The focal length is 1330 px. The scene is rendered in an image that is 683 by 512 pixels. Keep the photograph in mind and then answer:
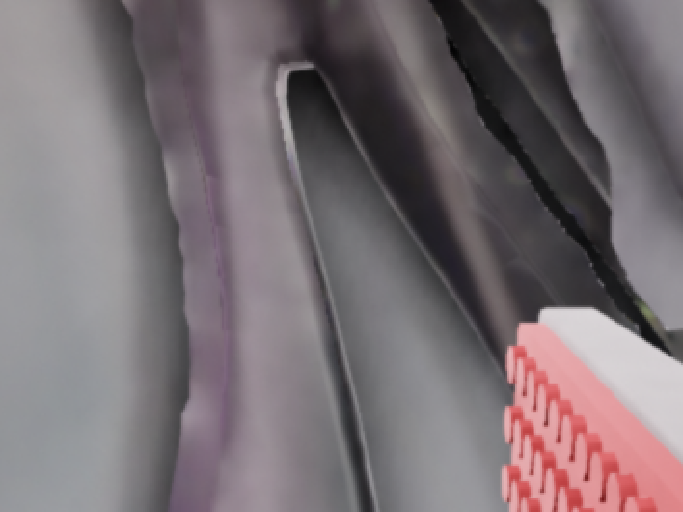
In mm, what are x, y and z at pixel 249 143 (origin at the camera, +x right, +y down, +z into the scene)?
(-14, -17, 200)

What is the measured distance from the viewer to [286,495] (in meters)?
0.196

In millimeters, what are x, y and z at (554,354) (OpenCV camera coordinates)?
(16, 7, 101)

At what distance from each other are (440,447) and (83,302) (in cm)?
6.1

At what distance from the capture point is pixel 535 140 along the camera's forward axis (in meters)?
0.195

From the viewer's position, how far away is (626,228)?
0.579ft

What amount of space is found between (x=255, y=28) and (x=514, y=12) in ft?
0.127

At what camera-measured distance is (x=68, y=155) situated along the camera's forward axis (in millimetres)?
207

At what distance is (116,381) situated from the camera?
20.7 cm

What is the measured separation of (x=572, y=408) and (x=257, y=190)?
4.35 inches

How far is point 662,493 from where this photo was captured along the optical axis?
0.073m

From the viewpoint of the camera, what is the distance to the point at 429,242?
7.90 inches

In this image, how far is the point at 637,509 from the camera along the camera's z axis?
7.4cm

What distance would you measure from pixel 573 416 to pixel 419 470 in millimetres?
122
